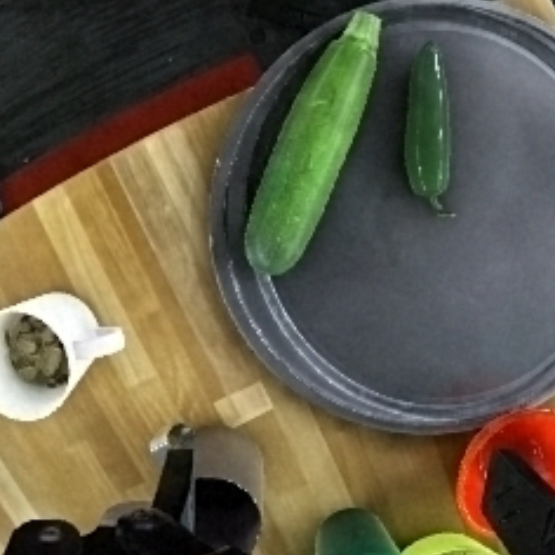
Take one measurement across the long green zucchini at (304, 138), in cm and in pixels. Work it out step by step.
Physical span: about 4.3 cm
Endpoints: (282, 129), (345, 155)
Span in pixels = sqrt((345 - 282)^2 + (155 - 129)^2) = 68 px
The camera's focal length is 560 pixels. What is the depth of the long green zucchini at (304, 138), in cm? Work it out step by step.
Distance from the camera = focal length * physical span / span in pixels = 560 * 4.3 / 68 = 35.4 cm
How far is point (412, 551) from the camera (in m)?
0.43
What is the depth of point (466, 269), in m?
0.39
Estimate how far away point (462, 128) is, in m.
0.36
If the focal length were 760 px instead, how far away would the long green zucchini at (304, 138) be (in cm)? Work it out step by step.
Distance from the camera = focal length * physical span / span in pixels = 760 * 4.3 / 68 = 48.1 cm
